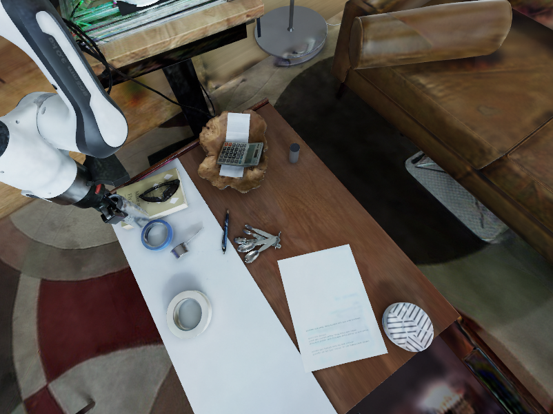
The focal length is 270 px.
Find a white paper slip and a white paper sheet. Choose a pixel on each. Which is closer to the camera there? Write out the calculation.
White paper slip: pixel (240, 125), depth ~ 95.5 cm
White paper sheet: pixel (338, 334), depth ~ 70.5 cm
Compare the depths: 70.5 < 95.5
Closer: white paper sheet
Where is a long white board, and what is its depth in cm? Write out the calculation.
Location: (242, 344)
Edges: (169, 357), (265, 297)
Size in pixels = sqrt((265 - 169)**2 + (357 - 297)**2) = 113 px
Physical size ~ 29.7 cm
Depth = focal length * physical size / size in pixels = 270 * 29.7 / 113 = 71.0 cm
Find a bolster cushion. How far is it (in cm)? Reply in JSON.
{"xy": [393, 38], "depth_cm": 89.6}
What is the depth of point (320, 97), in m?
1.497
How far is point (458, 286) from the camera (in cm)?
107.7
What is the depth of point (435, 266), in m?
1.114
